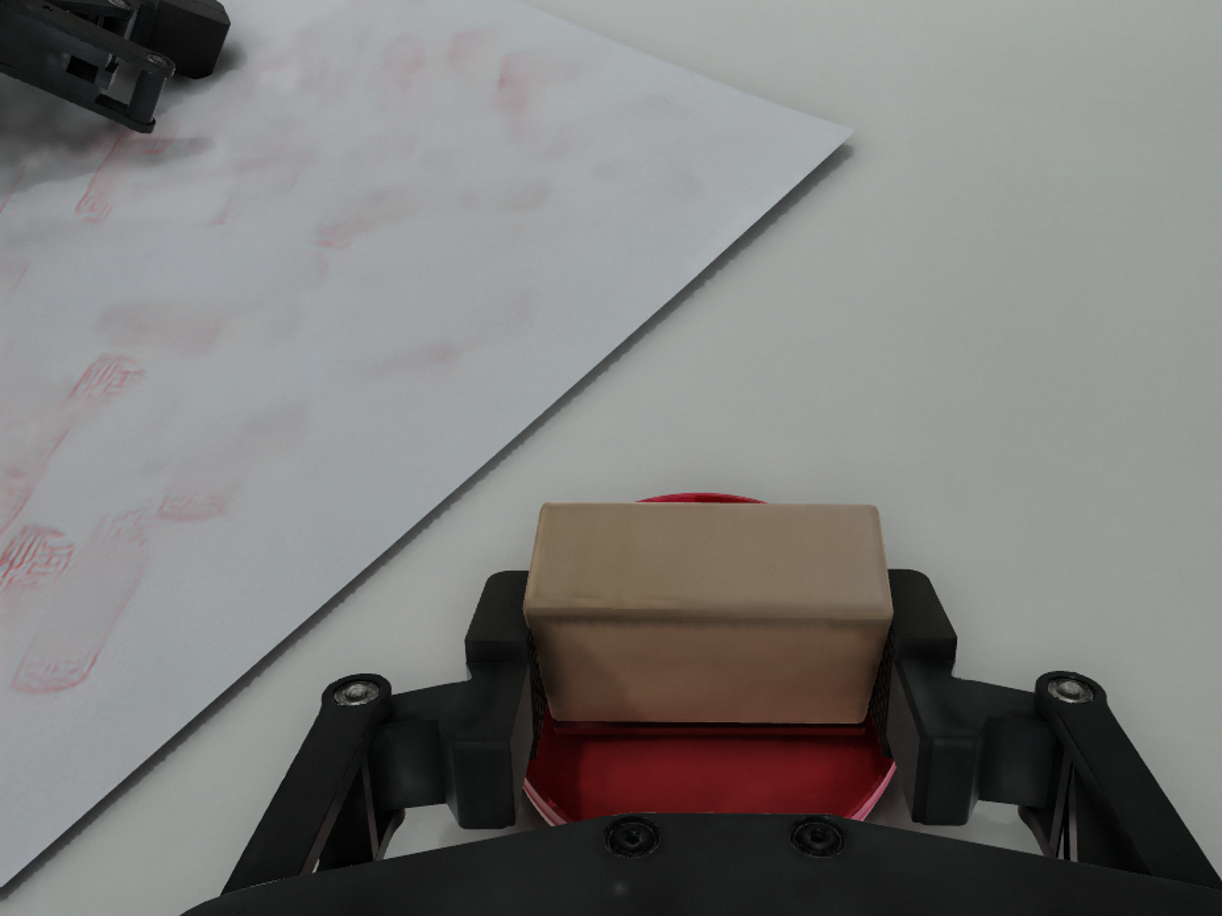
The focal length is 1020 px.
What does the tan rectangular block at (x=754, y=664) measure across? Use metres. approx. 0.045 metres
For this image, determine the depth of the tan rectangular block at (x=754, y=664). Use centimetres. approx. 13.3 centimetres
